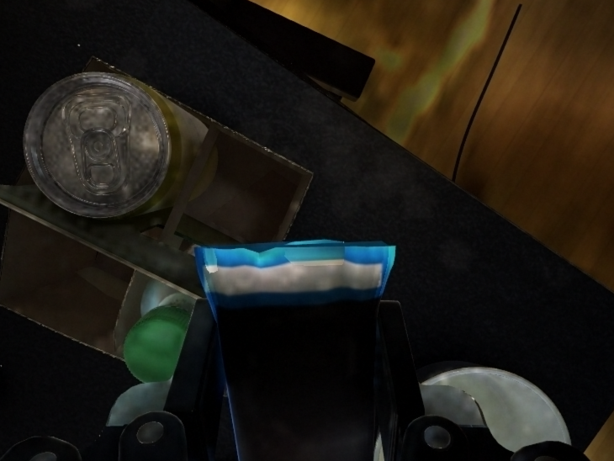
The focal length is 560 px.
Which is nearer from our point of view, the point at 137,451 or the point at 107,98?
the point at 137,451

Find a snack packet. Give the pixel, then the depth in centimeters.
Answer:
(326, 311), 13.0 centimeters

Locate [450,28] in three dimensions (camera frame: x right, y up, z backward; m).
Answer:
(0.278, 0.392, -1.084)

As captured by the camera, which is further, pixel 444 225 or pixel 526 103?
pixel 526 103

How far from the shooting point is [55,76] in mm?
351

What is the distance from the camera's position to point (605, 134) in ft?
3.663

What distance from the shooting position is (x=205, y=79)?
35.5cm

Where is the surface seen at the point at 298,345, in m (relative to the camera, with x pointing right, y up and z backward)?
(-0.002, -0.027, -0.134)

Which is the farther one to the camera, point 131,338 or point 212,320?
point 131,338

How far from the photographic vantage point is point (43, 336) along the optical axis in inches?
14.45

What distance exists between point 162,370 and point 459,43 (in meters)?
1.039

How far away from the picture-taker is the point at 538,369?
0.383 m

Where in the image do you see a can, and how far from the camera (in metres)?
[86,145], 0.213 metres

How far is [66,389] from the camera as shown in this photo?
1.217 feet

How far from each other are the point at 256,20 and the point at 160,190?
0.798 m

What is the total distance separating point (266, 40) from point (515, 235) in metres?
0.691

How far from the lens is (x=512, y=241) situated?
0.373 meters

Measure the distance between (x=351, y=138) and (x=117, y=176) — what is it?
7.21 inches

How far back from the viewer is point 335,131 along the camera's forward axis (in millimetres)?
362
